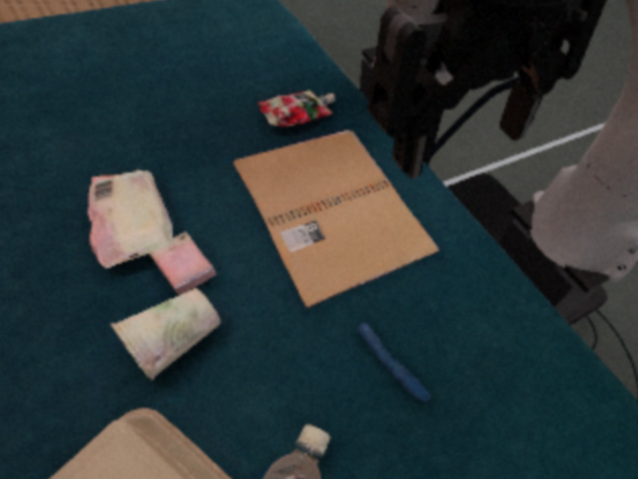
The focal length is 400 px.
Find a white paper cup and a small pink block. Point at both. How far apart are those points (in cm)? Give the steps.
White paper cup: at (153, 352), depth ≈ 42.5 cm
Small pink block: at (183, 250), depth ≈ 53.5 cm
Offset in the image plane ≈ 11.5 cm
Depth offset = 53.5 − 42.5 = 11.0 cm
Total distance = √(offset in the image plane² + depth offset²) = √(11.5² + 11.0²) = 15.9 cm
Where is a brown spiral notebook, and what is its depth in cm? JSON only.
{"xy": [309, 181], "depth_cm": 64.7}
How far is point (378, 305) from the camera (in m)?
0.54
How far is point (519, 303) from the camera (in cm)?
56.4
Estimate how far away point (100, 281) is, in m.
0.53
